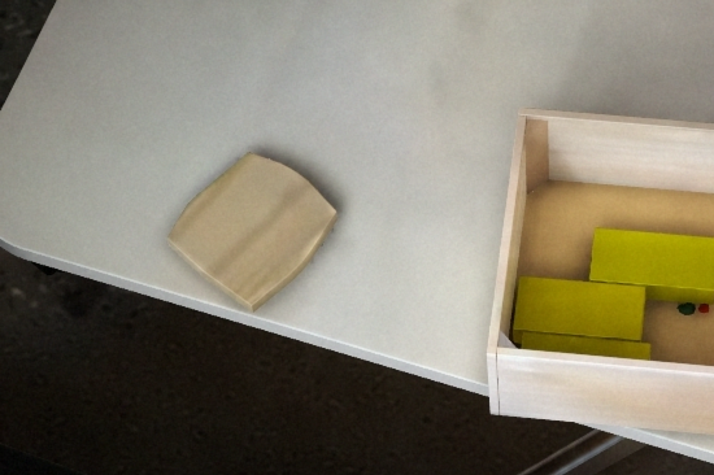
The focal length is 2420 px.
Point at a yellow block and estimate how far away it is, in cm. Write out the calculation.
Location: (689, 264)
Opposite edges: (651, 299), (657, 232)
Span in the image = √((657 − 651)² + (299 − 232)²) = 67 px
Physical span ≈ 3.2 cm
Distance = focal length × physical span / span in the image = 2420 × 3.2 / 67 = 115.6 cm
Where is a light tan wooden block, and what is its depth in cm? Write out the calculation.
Location: (258, 243)
Opposite edges: (204, 277), (304, 177)
Span in the image = √((304 − 204)² + (277 − 177)²) = 141 px
Physical span ≈ 7.1 cm
Distance = focal length × physical span / span in the image = 2420 × 7.1 / 141 = 121.9 cm
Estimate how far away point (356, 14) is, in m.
1.246
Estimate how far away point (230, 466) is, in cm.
193.8
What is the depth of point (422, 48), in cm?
123.5
